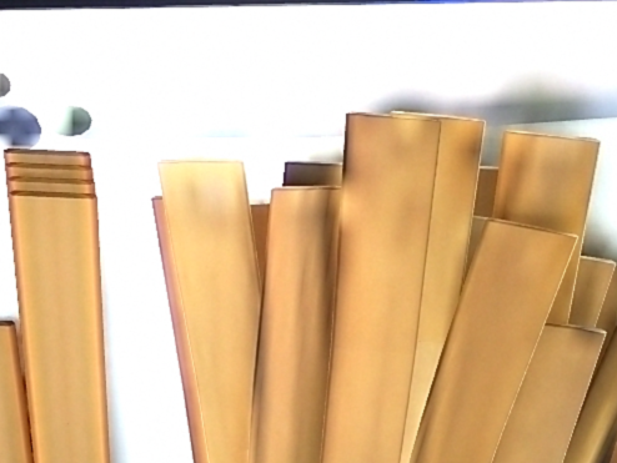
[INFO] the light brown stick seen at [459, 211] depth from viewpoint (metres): 0.219
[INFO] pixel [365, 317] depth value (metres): 0.231
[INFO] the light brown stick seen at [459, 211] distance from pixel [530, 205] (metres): 0.014
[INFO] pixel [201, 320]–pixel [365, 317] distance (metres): 0.038
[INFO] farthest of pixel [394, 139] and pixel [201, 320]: pixel [201, 320]
